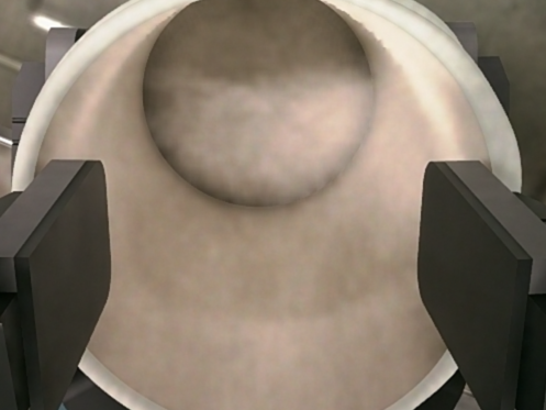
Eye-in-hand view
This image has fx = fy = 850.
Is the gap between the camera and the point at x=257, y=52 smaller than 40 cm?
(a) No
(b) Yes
b
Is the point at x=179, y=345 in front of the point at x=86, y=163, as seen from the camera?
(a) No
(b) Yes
a
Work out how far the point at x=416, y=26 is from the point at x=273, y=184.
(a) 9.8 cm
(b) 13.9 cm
a
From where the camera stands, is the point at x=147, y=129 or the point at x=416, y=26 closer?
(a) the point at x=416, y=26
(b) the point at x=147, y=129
a
